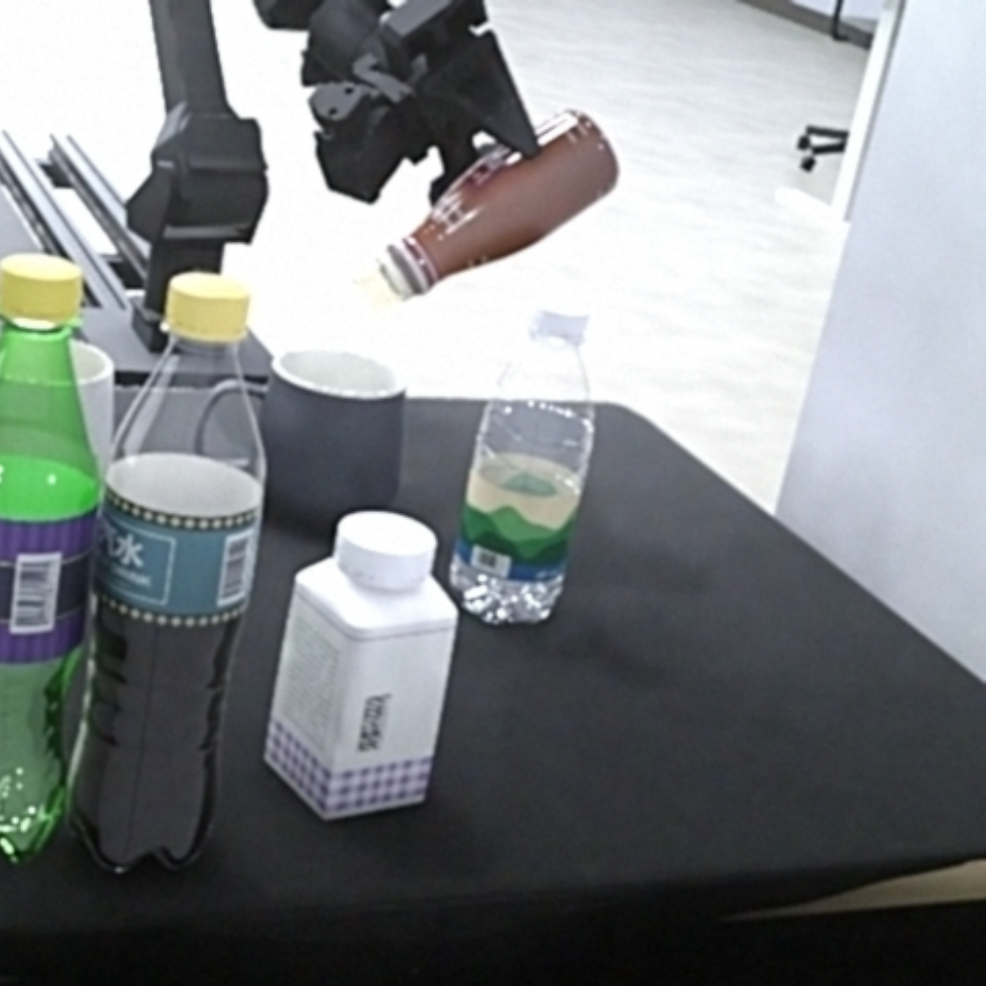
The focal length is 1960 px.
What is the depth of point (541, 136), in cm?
112.8
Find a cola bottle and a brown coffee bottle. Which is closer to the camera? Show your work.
Cola bottle: pixel (153, 625), depth ≈ 74.6 cm
Brown coffee bottle: pixel (496, 192), depth ≈ 111.7 cm
Comparison: 74.6 < 111.7
Closer to the camera: cola bottle
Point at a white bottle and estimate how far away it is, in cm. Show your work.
Position in the image: (356, 680)
Opposite edges: (336, 817), (391, 515)
Apparent size = sqrt((391 - 336)^2 + (817 - 515)^2) = 307 px
True size ≈ 13.4 cm
Depth = focal length * true size / apparent size = 1960 * 13.4 / 307 = 85.6 cm
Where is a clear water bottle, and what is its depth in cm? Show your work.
Position in the image: (526, 422)
Opposite edges: (498, 621), (562, 298)
Apparent size = sqrt((562 - 498)^2 + (621 - 298)^2) = 329 px
True size ≈ 17.9 cm
Depth = focal length * true size / apparent size = 1960 * 17.9 / 329 = 106.6 cm
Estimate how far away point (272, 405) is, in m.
1.14
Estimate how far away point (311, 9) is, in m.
1.26
